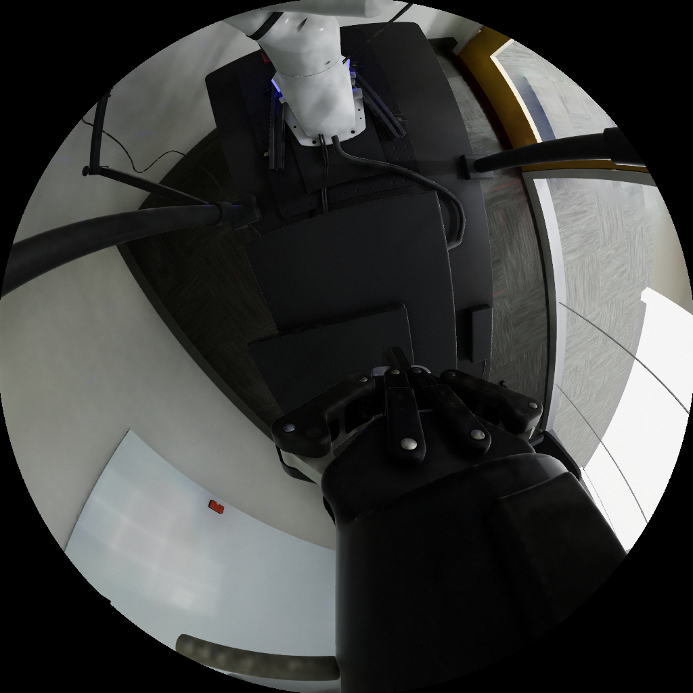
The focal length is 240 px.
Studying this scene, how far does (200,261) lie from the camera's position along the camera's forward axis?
131.7 cm

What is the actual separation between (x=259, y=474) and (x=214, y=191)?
2077 millimetres

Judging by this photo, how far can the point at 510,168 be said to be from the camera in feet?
3.21

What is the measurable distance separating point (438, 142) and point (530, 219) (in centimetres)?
137.2

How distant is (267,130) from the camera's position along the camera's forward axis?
1.114 ft

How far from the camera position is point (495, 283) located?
1391 mm

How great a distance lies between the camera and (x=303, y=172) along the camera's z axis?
1.287 ft

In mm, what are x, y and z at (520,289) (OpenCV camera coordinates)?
(1261, -410, 1401)

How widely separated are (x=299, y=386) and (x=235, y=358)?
4.505 feet

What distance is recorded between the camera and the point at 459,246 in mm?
479

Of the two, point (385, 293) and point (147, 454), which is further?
point (147, 454)

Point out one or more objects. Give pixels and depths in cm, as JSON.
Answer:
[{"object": "power brick", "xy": [482, 321], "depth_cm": 53.8}]

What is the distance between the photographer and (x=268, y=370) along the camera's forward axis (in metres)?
0.52

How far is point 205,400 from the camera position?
5.082 ft

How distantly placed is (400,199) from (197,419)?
67.82 inches

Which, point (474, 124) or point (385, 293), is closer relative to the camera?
point (385, 293)

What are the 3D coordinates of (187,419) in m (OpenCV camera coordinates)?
(-1.070, 0.493, 1.321)

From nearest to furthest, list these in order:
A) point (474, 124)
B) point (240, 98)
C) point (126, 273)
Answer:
point (240, 98) < point (474, 124) < point (126, 273)
